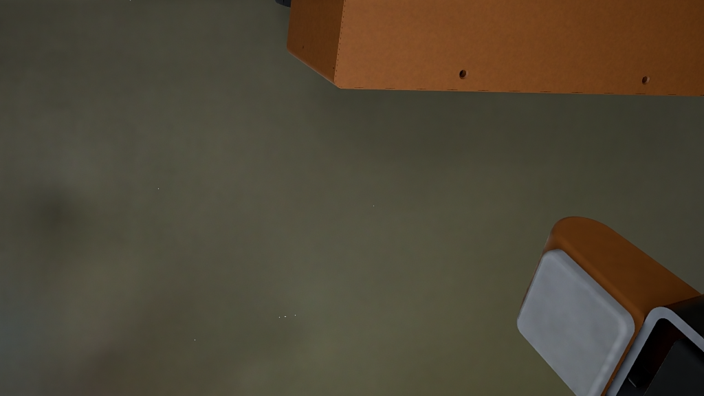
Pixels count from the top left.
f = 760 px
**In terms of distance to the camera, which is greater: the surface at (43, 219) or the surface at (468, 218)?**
The surface at (468, 218)

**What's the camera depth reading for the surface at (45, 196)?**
Approx. 1.07 m

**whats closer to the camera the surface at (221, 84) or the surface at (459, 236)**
The surface at (221, 84)

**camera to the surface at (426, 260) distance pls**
Approx. 1.40 m

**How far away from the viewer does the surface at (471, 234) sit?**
Approx. 1.42 m

